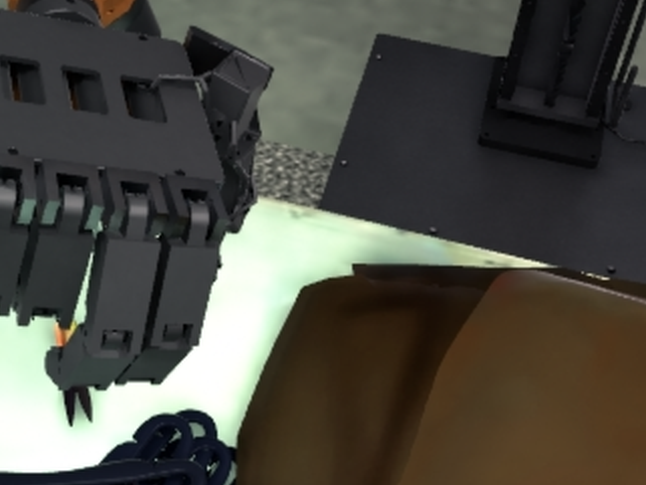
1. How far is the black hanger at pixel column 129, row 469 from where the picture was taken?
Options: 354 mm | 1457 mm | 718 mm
718 mm
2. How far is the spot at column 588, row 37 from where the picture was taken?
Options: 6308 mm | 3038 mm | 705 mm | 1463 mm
1463 mm
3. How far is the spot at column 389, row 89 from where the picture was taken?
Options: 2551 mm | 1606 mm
1606 mm
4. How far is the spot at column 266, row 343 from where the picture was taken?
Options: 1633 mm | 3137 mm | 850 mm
850 mm
